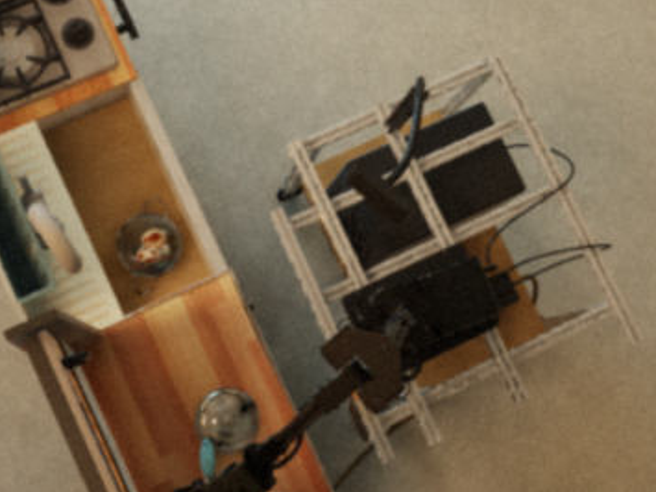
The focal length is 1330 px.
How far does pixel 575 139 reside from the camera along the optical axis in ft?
8.470

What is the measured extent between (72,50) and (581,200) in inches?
42.78

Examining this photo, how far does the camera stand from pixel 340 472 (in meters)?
2.438

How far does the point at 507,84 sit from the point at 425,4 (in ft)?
1.978

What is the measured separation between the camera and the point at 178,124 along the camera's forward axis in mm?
2482

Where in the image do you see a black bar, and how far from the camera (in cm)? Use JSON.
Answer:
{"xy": [121, 10], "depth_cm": 201.7}

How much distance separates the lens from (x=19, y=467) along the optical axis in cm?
236.4

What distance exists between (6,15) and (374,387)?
2.625ft

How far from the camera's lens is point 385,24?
2.562 meters

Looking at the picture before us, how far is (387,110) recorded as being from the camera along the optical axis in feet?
6.541

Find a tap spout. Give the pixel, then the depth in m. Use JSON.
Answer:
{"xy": [56, 239], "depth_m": 1.684}

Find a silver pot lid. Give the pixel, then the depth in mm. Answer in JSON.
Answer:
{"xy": [226, 411], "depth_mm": 1891}

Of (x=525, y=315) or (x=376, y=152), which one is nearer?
(x=376, y=152)

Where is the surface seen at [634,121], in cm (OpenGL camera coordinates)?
(60.0, 24.4, -260.3)

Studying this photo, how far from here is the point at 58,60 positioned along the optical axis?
191.8 centimetres

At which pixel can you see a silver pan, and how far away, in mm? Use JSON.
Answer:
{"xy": [126, 245], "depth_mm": 2013}

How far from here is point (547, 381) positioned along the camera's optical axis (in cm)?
251.1

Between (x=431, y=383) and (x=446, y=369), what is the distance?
0.037m

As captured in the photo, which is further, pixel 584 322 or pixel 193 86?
pixel 193 86

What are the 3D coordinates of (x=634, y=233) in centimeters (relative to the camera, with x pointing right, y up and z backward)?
(59.0, 2.3, -257.2)

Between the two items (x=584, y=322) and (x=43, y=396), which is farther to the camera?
(x=43, y=396)
